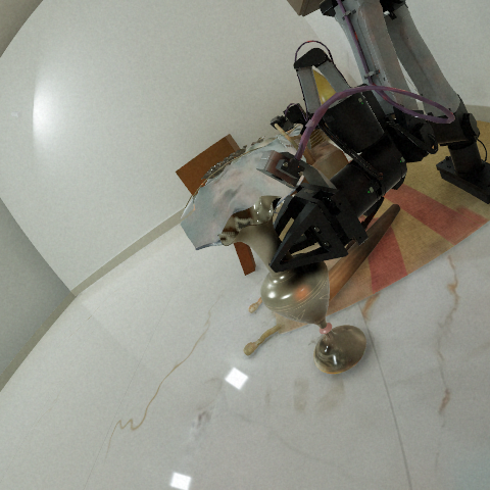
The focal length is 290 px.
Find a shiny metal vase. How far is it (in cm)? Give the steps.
Position in the image: (297, 295)
Endpoints: (267, 307), (327, 267)
Size in the image = sqrt((327 - 267)^2 + (307 - 267)^2) = 72 px
Actual size: about 8.2 cm
Depth = focal length * actual size / size in the image = 290 * 8.2 / 72 = 33.0 cm
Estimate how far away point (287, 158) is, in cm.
29.0
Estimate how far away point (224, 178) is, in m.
0.727
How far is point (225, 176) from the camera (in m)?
0.726
